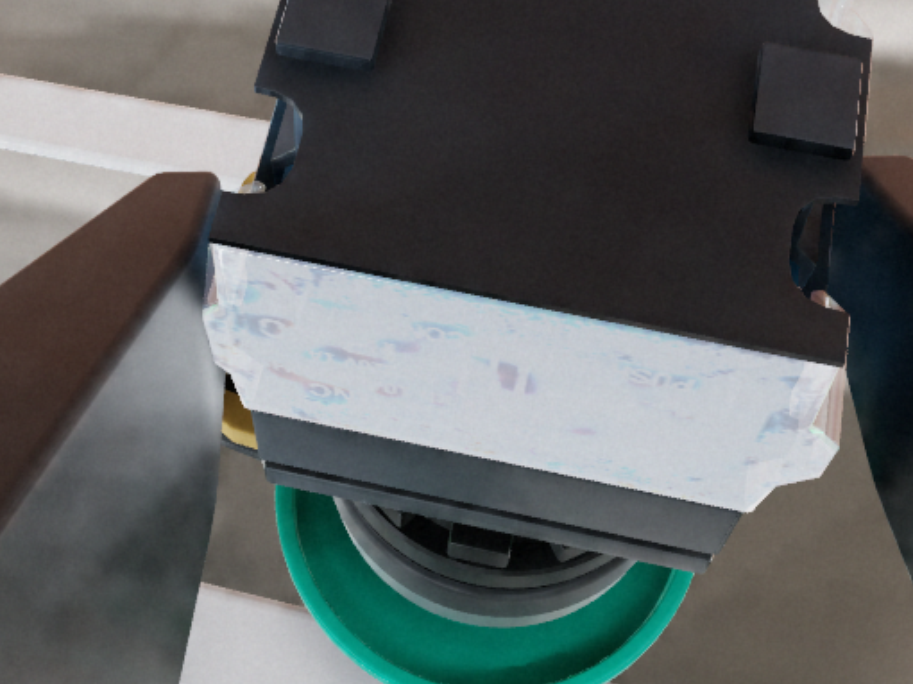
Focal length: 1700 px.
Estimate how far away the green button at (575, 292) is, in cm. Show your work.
Actual size: about 3.2 cm
Opposite edges: (211, 230), (848, 339)
Apparent size = sqrt((848 - 211)^2 + (339 - 230)^2) = 646 px
Depth = focal length * actual size / apparent size = 1700 * 3.2 / 646 = 8.4 cm
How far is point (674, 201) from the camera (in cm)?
8.8
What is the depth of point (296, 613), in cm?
17.0
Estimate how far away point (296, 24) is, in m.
0.09
